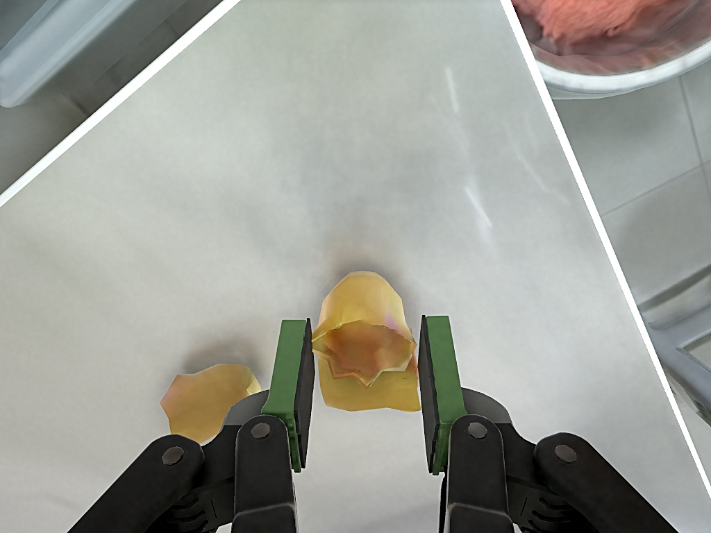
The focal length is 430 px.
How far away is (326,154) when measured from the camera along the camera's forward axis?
0.475 feet

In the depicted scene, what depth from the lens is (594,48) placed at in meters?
0.383

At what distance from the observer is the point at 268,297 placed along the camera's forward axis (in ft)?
0.573

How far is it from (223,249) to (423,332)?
0.268 feet

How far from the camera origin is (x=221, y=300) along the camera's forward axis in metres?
0.175

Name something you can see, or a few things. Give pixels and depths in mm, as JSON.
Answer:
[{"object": "dumpling", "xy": [378, 340], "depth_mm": 139}, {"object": "white round container", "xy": [664, 73], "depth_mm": 343}]

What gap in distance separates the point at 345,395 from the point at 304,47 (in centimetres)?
12.2

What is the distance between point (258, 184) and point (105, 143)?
5.1 centimetres

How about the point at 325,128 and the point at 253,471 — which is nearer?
the point at 253,471

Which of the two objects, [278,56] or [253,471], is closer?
[253,471]

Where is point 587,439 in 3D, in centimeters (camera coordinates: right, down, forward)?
(11.8, 8.8, 22.0)

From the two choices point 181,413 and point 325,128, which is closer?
point 325,128

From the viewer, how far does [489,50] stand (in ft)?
0.423

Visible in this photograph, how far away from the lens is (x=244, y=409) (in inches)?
4.46

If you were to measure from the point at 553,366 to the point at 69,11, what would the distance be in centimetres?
72.4

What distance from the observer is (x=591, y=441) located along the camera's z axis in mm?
221

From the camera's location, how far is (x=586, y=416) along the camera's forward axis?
21.1 centimetres

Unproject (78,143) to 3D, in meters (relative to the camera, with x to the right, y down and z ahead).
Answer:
(-0.092, -0.041, 0.143)
